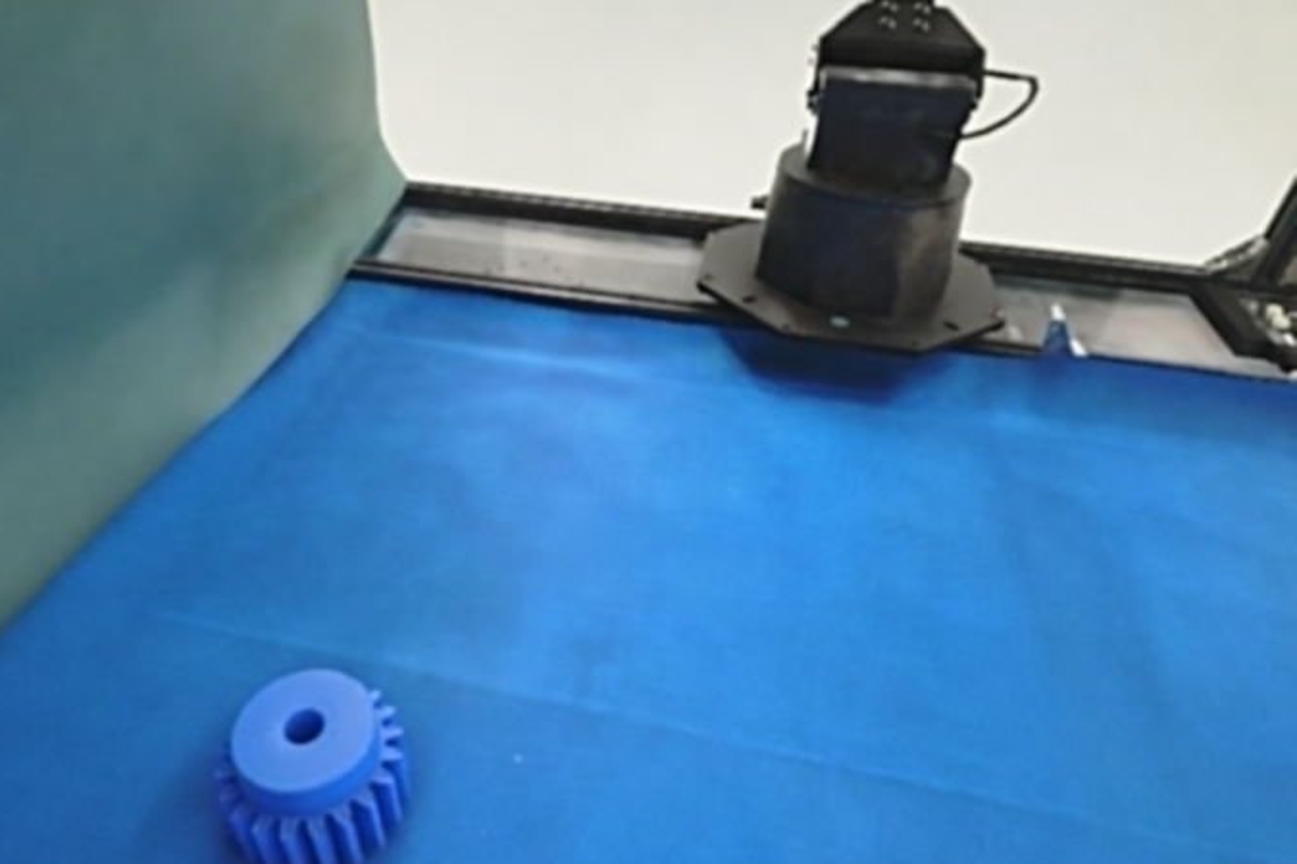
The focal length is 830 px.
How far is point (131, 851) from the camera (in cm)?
30.2
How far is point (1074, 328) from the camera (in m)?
0.625
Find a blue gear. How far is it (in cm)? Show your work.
Position in the image: (310, 803)
Edges: (221, 790), (407, 759)
Size in the image = sqrt((407 - 221)**2 + (790 - 759)**2) = 189 px
Actual size ~ 6.4 cm
Distance from the camera = focal length * actual size / size in the image = 830 * 6.4 / 189 = 28.1 cm
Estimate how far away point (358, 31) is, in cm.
67.9
